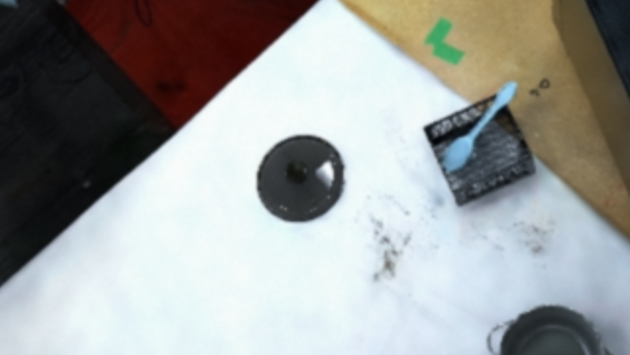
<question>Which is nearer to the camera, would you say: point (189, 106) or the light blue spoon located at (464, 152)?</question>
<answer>The light blue spoon located at (464, 152).</answer>
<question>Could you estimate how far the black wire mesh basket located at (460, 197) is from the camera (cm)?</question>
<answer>139 centimetres.</answer>
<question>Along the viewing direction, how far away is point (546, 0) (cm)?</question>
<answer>149 centimetres.</answer>
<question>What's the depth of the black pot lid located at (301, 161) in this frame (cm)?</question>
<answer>146 centimetres.</answer>
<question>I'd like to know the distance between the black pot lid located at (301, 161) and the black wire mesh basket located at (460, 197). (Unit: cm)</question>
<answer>22 centimetres.</answer>
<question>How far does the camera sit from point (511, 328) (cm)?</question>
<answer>131 centimetres.</answer>
